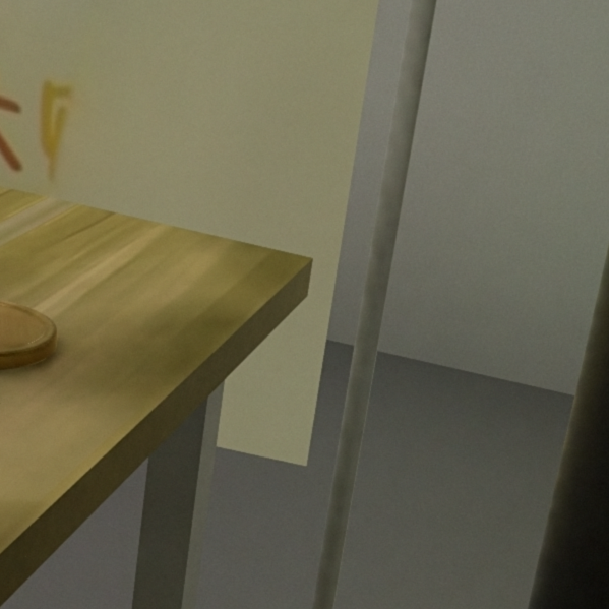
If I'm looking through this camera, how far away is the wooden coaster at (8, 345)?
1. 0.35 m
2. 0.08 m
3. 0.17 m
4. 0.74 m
4.
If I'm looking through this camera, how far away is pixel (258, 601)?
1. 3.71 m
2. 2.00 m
2.
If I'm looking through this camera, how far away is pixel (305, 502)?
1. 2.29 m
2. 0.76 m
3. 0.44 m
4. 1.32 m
1.
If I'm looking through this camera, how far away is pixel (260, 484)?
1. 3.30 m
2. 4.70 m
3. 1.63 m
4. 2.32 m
4.
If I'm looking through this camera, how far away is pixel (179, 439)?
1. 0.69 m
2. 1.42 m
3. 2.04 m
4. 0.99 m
4.
